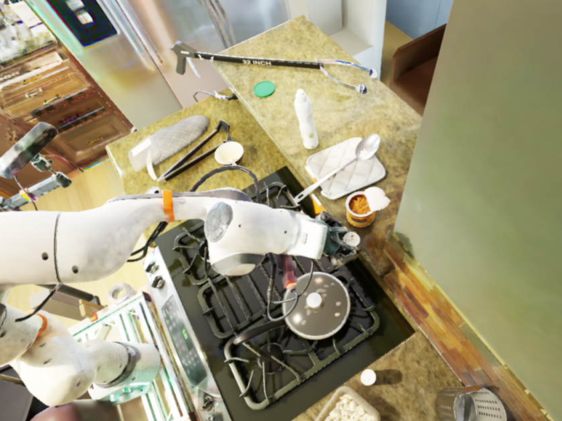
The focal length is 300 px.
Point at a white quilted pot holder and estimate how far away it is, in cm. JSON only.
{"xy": [343, 184], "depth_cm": 94.2}
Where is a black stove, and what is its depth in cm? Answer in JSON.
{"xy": [217, 331], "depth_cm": 93.7}
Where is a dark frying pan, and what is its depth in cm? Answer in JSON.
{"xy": [239, 338], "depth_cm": 84.7}
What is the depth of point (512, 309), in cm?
48.8
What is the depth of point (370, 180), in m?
0.945
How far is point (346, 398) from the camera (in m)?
0.828
